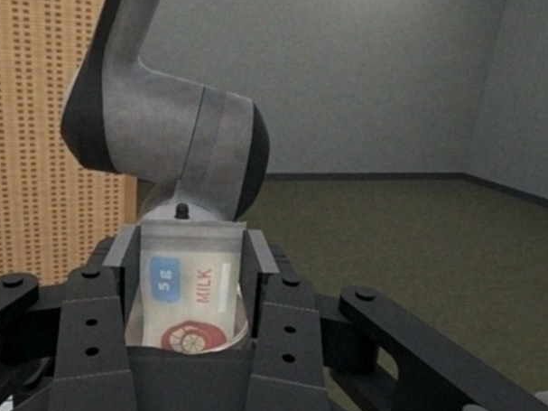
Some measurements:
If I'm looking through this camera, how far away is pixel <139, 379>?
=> About 7.5 centimetres from the camera.
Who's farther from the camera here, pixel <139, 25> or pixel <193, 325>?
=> I think pixel <139, 25>.
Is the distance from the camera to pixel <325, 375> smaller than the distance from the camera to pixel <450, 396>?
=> no
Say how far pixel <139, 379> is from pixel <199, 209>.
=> ~26.1 centimetres
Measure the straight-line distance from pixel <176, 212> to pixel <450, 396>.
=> About 23.9 centimetres, straight-line.
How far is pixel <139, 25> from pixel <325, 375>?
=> About 153.7 centimetres apart.
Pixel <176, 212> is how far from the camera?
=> Around 30.0 centimetres.
